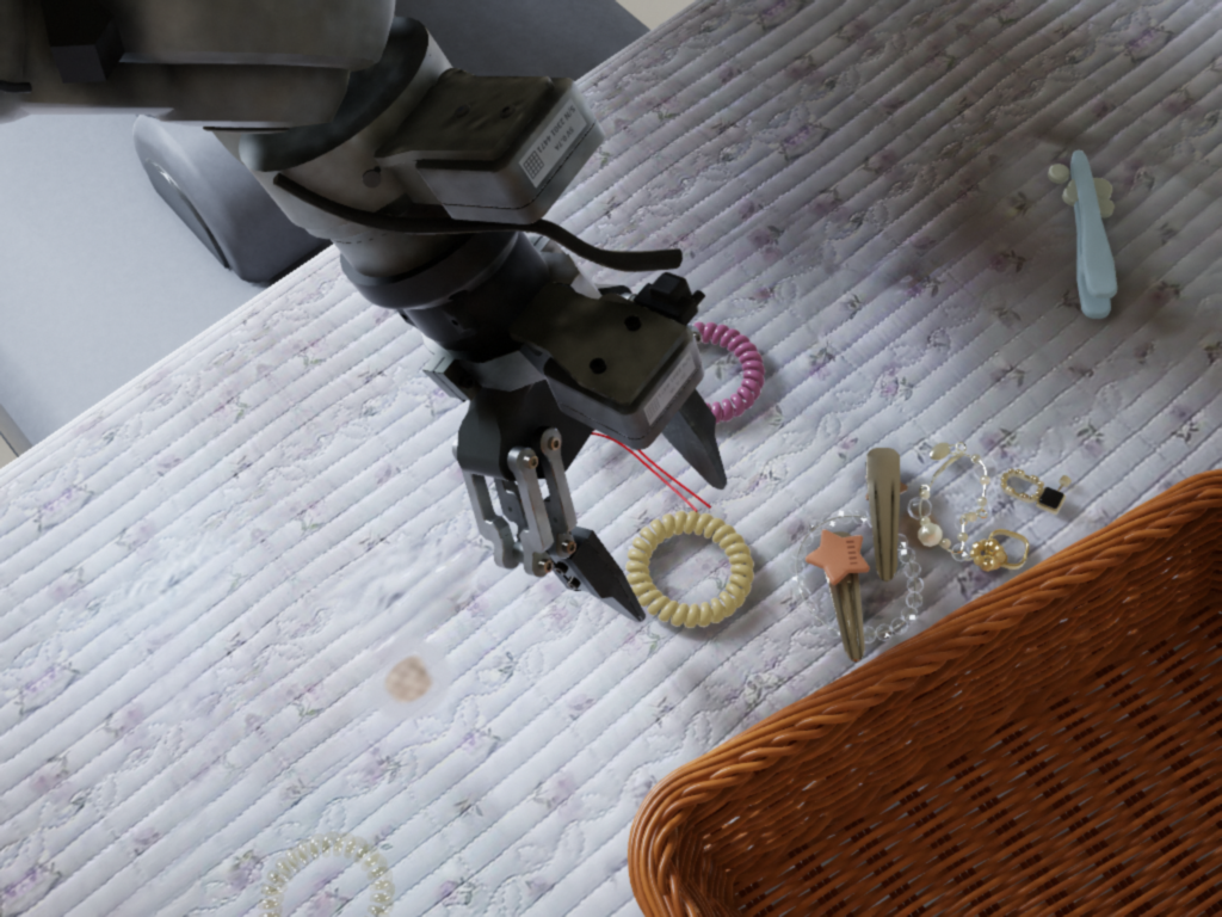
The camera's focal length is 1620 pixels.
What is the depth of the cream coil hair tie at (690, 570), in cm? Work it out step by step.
Real span ≈ 5.4 cm
Endpoints: (663, 514), (717, 623)
Span in the image = √((717 − 663)² + (623 − 514)²) = 122 px
Distance from the camera = focal length × real span ÷ span in the image = 1620 × 5.4 ÷ 122 = 71.7 cm
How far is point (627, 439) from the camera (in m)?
0.55
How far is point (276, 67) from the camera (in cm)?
47.4
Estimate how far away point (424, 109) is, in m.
0.51
